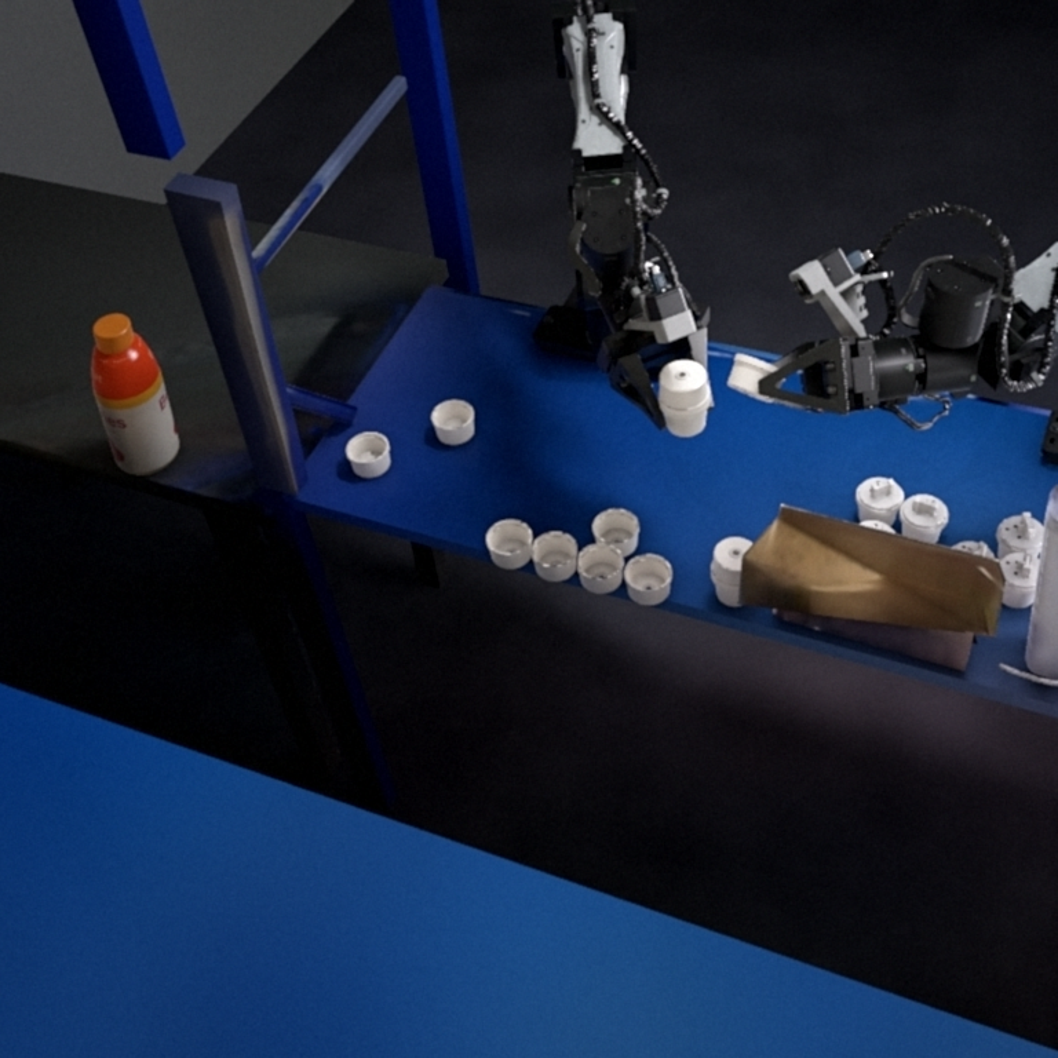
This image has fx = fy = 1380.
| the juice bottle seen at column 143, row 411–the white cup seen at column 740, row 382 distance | 0.74m. |
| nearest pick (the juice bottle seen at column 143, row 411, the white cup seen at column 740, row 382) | The white cup. |
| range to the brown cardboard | 1.34m. |
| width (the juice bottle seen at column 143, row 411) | 0.08m. |
